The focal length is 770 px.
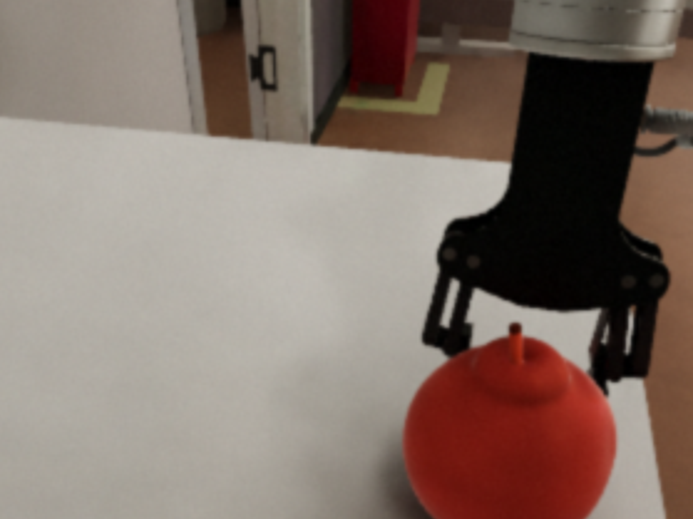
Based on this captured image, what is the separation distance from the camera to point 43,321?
423 millimetres

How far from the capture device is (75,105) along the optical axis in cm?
97.1

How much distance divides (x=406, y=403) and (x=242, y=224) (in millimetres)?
197

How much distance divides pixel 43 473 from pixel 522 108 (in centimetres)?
25.3

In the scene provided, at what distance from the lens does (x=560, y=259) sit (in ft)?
1.000

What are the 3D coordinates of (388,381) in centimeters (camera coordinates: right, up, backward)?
(2.1, -6.3, -38.5)

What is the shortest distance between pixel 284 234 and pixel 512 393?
26.1cm

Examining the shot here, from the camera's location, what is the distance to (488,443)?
269 millimetres

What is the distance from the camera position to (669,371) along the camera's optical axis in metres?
1.516

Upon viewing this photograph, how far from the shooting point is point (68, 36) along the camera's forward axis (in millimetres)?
944

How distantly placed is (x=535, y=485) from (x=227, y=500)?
132 mm

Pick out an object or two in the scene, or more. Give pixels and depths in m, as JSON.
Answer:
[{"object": "red round toy", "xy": [490, 433], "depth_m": 0.269}]

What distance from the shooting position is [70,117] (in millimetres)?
961

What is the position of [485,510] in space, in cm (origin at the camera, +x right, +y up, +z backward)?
(5.1, -9.2, -27.2)

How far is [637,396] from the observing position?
0.378 m
